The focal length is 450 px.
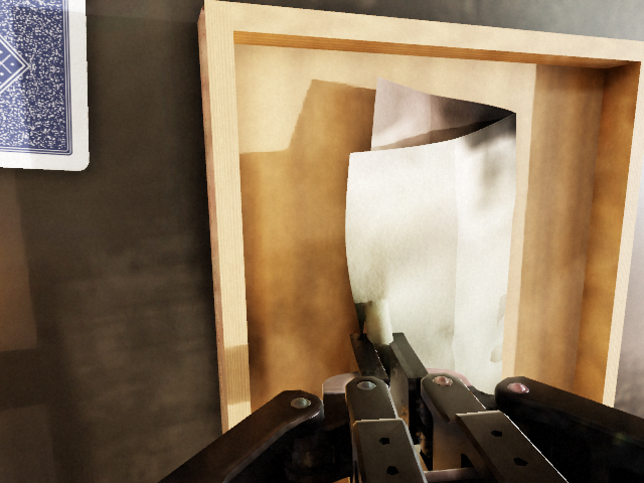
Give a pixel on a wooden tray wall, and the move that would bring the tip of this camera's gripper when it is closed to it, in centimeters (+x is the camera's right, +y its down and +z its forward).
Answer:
(222,171), offset (-5.2, -6.6, -2.4)

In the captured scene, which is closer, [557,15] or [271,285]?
[271,285]

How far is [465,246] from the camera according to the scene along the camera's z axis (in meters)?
0.180

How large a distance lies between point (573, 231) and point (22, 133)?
0.233 meters

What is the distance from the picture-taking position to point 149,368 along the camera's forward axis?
0.565ft

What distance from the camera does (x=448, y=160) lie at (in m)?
0.171

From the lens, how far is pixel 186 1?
0.508 ft

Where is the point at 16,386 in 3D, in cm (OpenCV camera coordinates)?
(-10.6, 5.1, 15.8)

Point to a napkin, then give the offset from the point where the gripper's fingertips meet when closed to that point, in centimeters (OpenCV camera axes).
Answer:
[439,213], offset (2.4, -5.4, 0.2)

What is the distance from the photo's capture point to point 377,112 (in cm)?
16.6

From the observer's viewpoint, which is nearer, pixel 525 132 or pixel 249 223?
pixel 249 223

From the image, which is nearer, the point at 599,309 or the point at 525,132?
the point at 525,132

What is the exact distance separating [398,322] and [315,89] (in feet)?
0.301

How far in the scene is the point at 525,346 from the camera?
8.82 inches

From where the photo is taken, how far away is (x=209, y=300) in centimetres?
17.5

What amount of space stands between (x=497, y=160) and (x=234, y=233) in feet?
0.376

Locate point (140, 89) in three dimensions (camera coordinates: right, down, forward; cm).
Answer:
(-6.2, -5.2, 15.5)

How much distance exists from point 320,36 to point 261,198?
2.31 inches

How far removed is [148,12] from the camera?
0.497 ft
